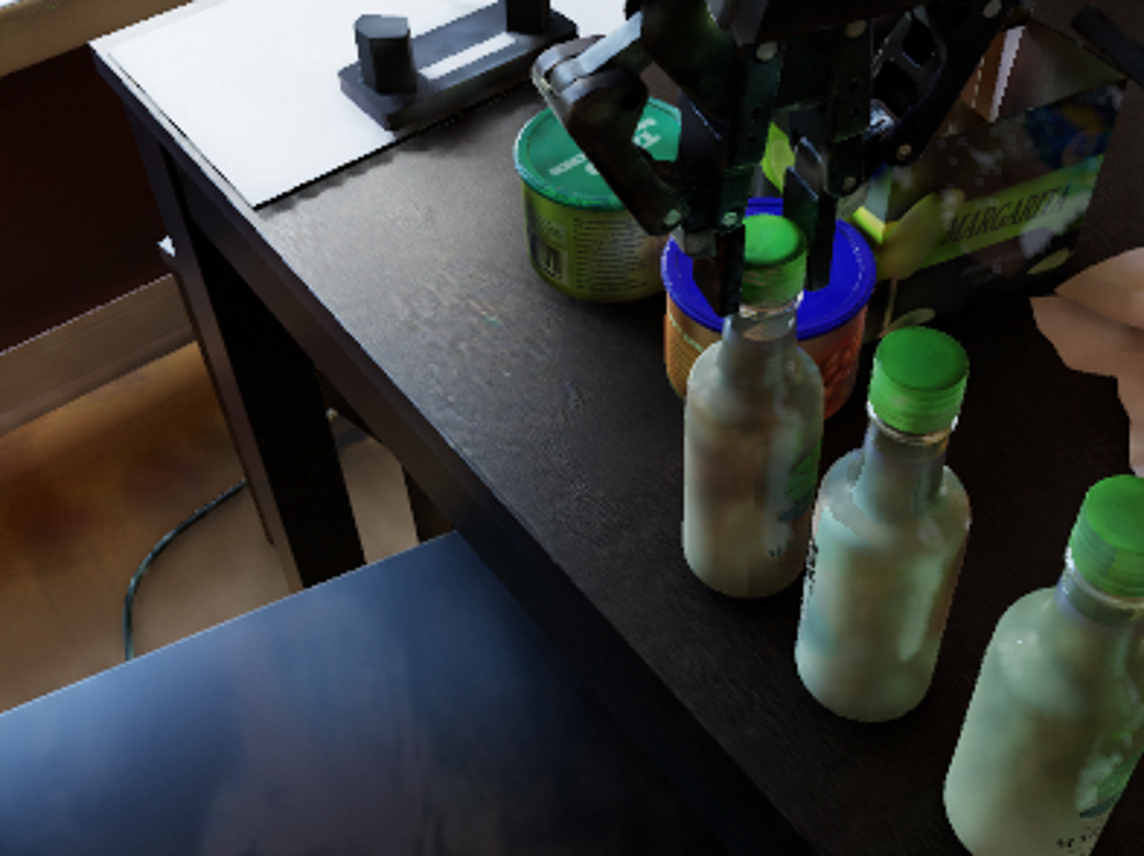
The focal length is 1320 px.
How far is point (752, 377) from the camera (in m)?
0.43
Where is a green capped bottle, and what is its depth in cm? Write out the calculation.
Pixel: (871, 516)
Edges: (809, 546), (957, 580)
Size in the image = √((957 - 809)² + (580 - 546)²) = 152 px
Real size ≈ 4.7 cm
Distance = focal length × real size / size in the image = 1320 × 4.7 / 152 = 40.8 cm
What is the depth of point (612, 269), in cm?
61.3
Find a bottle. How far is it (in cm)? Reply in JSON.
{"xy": [1098, 711], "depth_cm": 35.6}
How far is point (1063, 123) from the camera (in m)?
0.55
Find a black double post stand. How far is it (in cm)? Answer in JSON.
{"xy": [408, 71], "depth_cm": 72.8}
